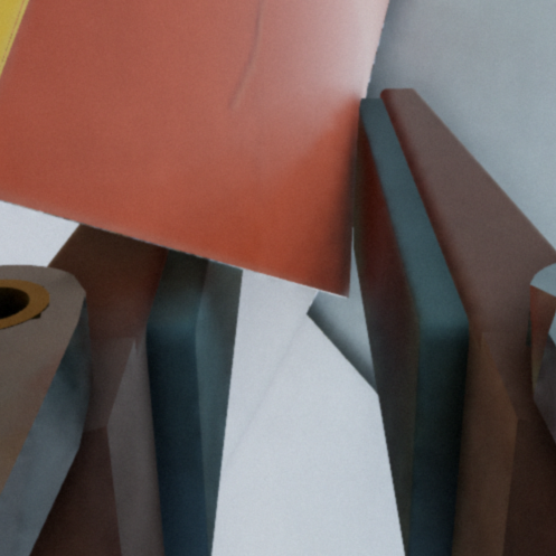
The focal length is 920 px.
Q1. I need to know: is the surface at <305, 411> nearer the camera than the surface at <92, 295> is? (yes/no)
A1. no

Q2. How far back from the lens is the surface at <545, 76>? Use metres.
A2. 0.127

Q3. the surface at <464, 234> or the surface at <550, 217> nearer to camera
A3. surface at <464, 234>

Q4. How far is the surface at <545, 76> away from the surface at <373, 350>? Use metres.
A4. 0.059

